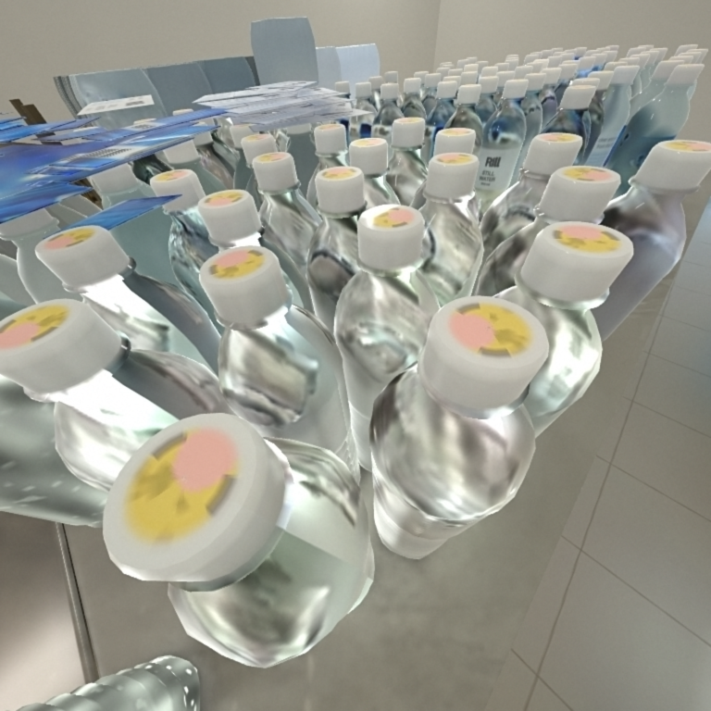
(1) Which is further off, the spot at (566,285) or the unlabelled bottle seen at (218,488)?
Solution: The spot at (566,285) is further.
(2) Which sits in front relative to the camera, the spot at (321,381) or the spot at (632,280)?
Solution: The spot at (321,381) is closer.
(3) From the camera, how far is the spot at (78,188)? Use metres.
Solution: It's roughly 0.161 meters from the lens.
(4) depth of the spot at (409,152)
Use metres.
Solution: It's 0.237 meters away.
(5) Which one is closer to the lens, the spot at (247,538) or the spot at (288,392), in this image?
Solution: the spot at (247,538)
(6) how far is the spot at (78,188) from the unlabelled bottle seen at (218,488) in real life
Use metres.
Solution: ~0.221 meters
(7) Checking: how far is the spot at (632,280) from the spot at (566,285)? Use metres.
Solution: roughly 0.130 meters
